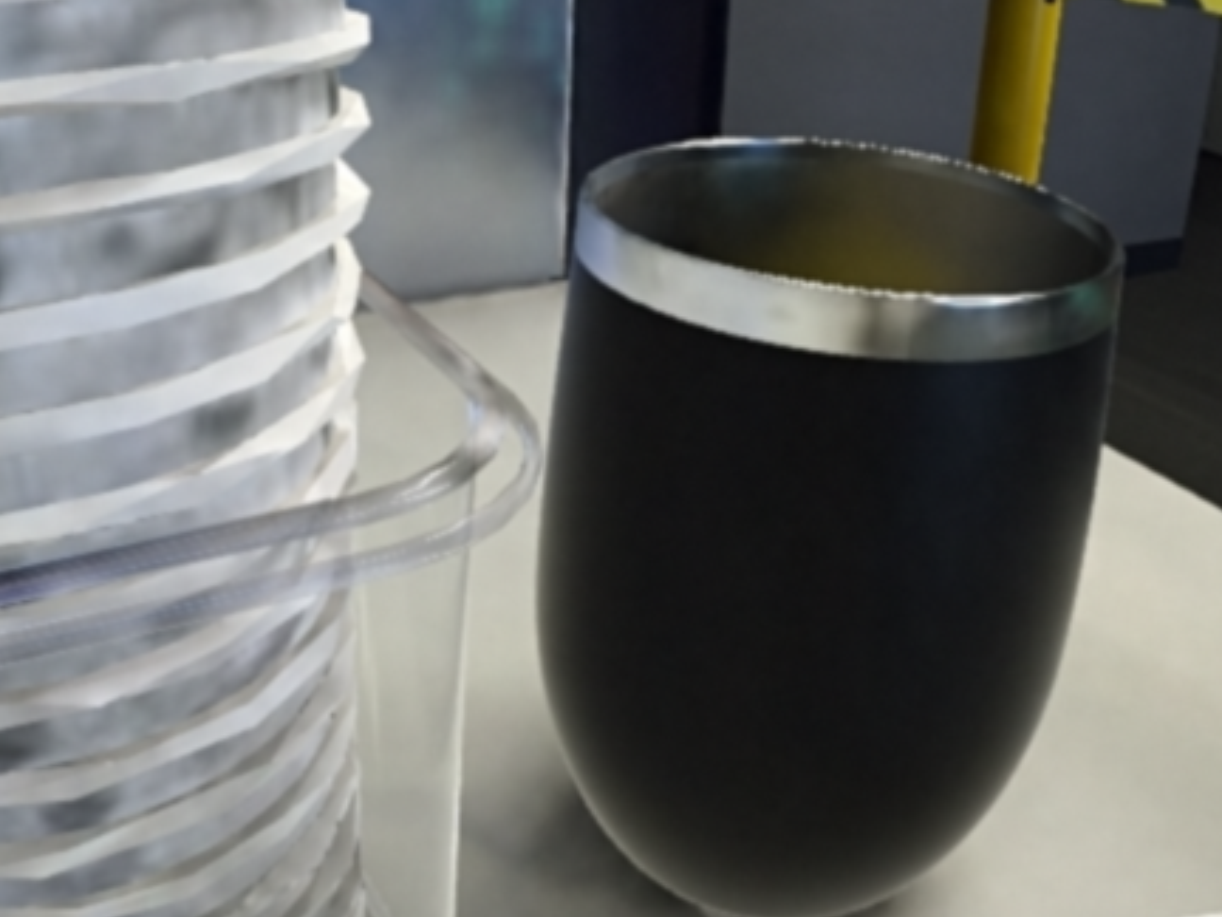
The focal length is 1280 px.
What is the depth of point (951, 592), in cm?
15.8
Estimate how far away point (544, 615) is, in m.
0.20
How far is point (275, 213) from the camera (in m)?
0.12
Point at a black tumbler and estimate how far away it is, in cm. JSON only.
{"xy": [725, 598], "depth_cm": 16.2}
